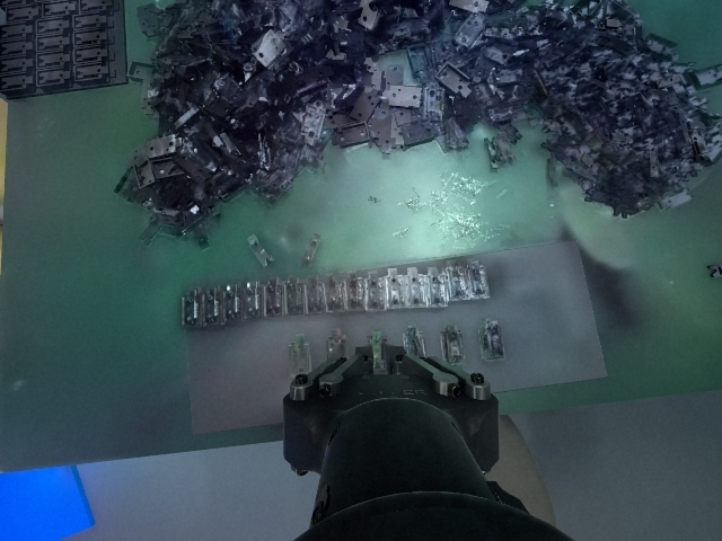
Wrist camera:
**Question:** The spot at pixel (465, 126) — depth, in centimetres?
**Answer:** 25.0 cm

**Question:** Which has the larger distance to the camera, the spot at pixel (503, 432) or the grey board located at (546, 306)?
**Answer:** The spot at pixel (503, 432)

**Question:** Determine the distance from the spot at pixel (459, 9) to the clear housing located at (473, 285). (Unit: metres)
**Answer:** 0.285 m

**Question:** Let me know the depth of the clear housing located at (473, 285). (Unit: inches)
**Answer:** 9.2 in

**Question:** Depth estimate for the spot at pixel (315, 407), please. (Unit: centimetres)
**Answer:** 10.3 cm

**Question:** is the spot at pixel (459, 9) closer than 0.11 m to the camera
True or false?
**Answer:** False

